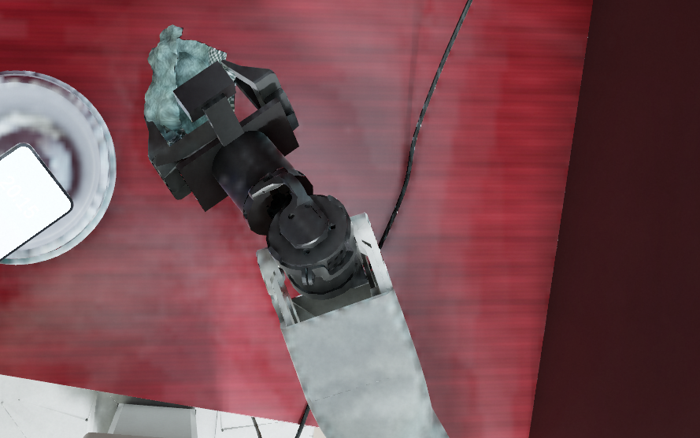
Prompt: depth of the bowl at pixel (51, 254)
Response: roughly 34.8 inches

Prompt: hey which is further back, the spot at (287, 261) or the black charger cable at pixel (466, 10)
Response: the black charger cable at pixel (466, 10)

Prompt: The spot at (358, 397) and the spot at (86, 154): which is further from the camera?
Response: the spot at (86, 154)

Prompt: What's the distance to the spot at (358, 340) from the camera position?
Response: roughly 27.8 inches

Prompt: depth from camera for the spot at (244, 173)
Response: roughly 29.5 inches

Prompt: How much farther than the spot at (177, 122) is the spot at (142, 430) from the camera?
Response: roughly 17.2 inches

Prompt: Any idea how far the bowl at pixel (51, 254) is from the black charger cable at pixel (466, 10)?
Response: roughly 17.9 inches

